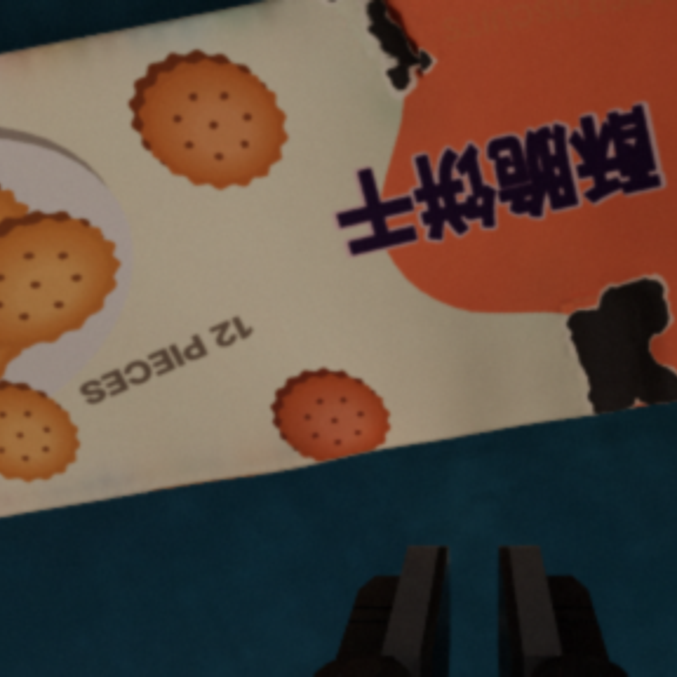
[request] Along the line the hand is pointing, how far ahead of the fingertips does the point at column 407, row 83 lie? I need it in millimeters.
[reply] 38 millimeters
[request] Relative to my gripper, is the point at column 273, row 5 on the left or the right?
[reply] left
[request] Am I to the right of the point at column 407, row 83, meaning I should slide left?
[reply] yes
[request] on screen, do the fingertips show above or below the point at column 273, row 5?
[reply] below
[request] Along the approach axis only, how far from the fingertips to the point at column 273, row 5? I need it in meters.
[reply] 0.038 meters
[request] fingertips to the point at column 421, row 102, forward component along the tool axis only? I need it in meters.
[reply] 0.039 meters
